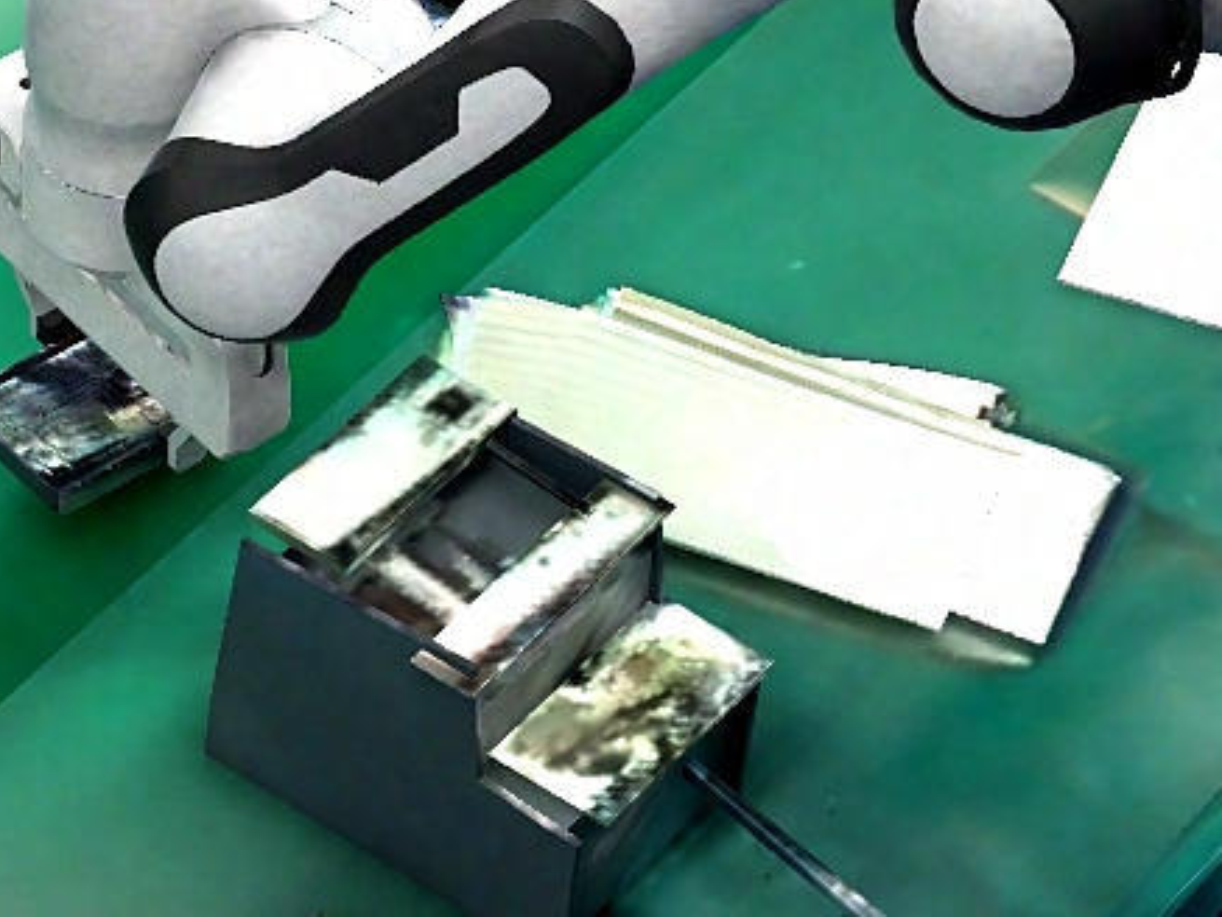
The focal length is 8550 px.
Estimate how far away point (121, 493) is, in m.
3.793
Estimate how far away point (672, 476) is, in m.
3.780
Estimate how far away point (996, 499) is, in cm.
377.8
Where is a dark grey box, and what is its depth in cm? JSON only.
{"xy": [473, 557], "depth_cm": 359.1}
